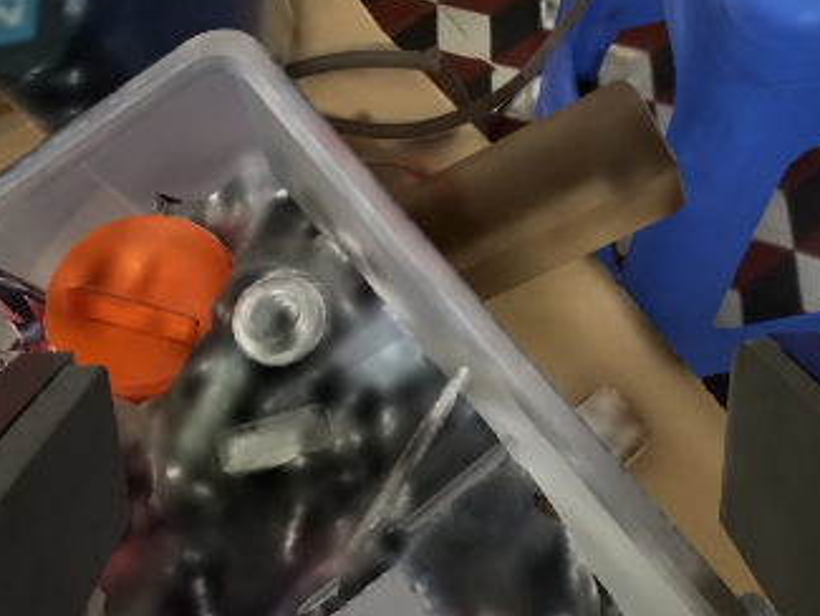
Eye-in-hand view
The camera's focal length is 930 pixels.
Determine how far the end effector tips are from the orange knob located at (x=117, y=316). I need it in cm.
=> Distance is 7.0cm.
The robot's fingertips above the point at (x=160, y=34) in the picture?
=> No.
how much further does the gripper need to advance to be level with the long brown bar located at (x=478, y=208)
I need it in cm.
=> Close to 11.9cm.
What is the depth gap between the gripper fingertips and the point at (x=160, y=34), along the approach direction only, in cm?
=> The point at (x=160, y=34): 13.8cm.
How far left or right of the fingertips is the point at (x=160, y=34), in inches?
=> 2.0in to the left, approximately.
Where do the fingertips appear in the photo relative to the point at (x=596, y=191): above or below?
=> In the photo, the fingertips are below the point at (x=596, y=191).
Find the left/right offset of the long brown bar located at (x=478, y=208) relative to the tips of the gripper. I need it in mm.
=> Roughly 15mm to the right for the long brown bar located at (x=478, y=208).
